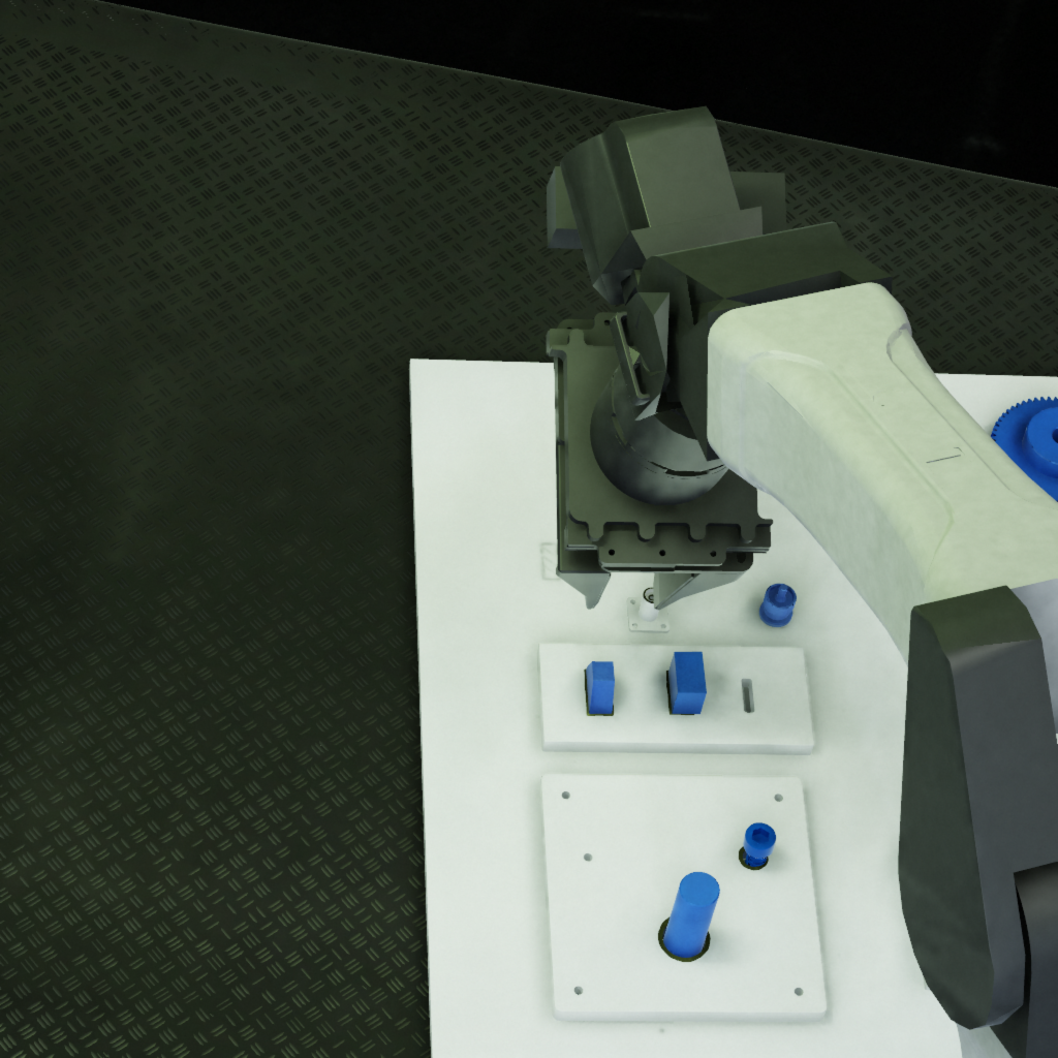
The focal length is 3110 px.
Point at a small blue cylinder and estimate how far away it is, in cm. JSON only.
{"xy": [757, 853], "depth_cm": 127.6}
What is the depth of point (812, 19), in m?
2.095
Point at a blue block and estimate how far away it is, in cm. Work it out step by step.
Location: (690, 679)
Opposite edges: (687, 652), (687, 713)
Size in the image = 713 - 652 = 61 px
Actual size ≈ 2.6 cm
Depth = focal length · actual size / size in the image = 3110 · 2.6 / 61 = 132.6 cm
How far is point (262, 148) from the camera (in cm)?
151.1
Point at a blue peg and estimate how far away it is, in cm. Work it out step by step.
Location: (683, 928)
Opposite edges: (672, 908), (710, 920)
Size in the image = √((710 - 672)² + (920 - 908)²) = 40 px
Actual size ≈ 1.6 cm
Depth = focal length · actual size / size in the image = 3110 · 1.6 / 40 = 124.4 cm
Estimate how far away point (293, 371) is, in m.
1.434
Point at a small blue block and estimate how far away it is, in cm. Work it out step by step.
Location: (595, 685)
Opposite edges: (600, 661), (600, 713)
Size in the image = 713 - 661 = 52 px
Actual size ≈ 2.3 cm
Depth = focal length · actual size / size in the image = 3110 · 2.3 / 52 = 137.6 cm
